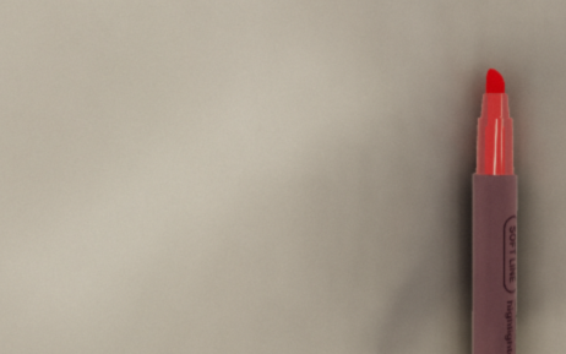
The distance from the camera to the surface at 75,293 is 17 cm.
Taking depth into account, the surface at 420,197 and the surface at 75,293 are 10 cm apart.
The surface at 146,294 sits 17 cm from the camera.
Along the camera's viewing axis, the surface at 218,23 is 16 cm out.
